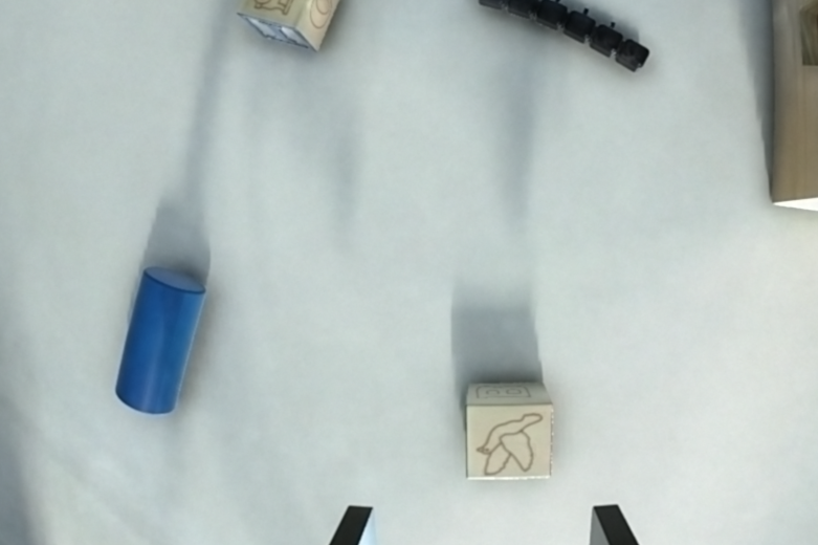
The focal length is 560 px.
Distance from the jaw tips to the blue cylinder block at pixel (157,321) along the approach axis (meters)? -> 0.050 meters.
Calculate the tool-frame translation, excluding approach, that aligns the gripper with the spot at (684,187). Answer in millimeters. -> Right 85 millimeters, up 105 millimeters.
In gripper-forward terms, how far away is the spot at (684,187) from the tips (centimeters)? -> 7.6 centimeters.
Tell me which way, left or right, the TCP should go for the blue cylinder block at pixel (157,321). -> Left.
